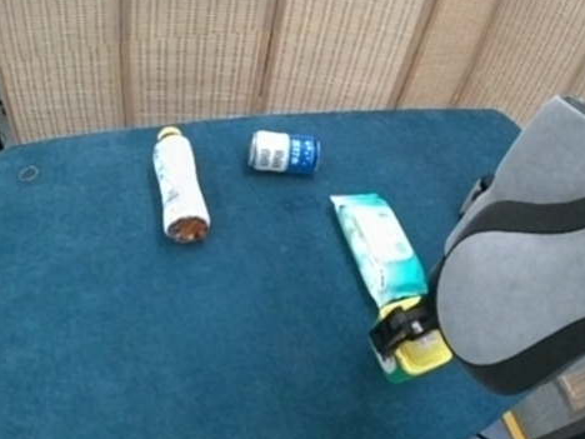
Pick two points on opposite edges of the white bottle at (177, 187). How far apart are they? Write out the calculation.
Real size ~ 5.5 cm
Edge pixels: (161, 190), (197, 184)
Size in pixels = sqrt((197 - 161)**2 + (190 - 184)**2) = 36 px
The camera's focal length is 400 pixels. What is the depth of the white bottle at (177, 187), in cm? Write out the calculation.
Distance = focal length * real size / size in pixels = 400 * 5.5 / 36 = 61.1 cm
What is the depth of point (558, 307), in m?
0.125
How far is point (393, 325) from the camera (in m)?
0.355
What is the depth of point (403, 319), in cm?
34.5
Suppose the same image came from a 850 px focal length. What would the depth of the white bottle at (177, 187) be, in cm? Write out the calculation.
Distance = focal length * real size / size in pixels = 850 * 5.5 / 36 = 129.9 cm
